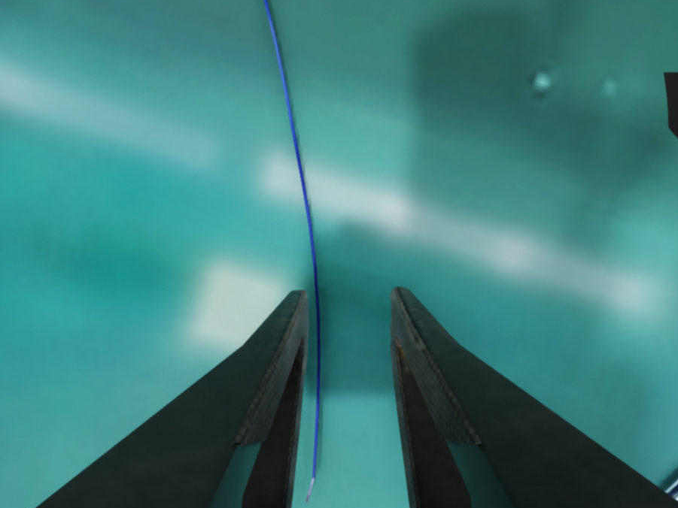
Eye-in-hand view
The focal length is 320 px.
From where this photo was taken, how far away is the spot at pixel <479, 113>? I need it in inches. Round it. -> 5
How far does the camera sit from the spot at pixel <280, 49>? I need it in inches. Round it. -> 5
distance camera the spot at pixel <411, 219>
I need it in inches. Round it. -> 5
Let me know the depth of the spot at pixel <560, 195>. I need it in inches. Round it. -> 5
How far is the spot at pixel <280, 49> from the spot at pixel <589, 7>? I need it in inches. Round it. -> 5
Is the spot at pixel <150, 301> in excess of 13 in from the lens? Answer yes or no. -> no
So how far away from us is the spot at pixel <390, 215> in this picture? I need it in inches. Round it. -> 5
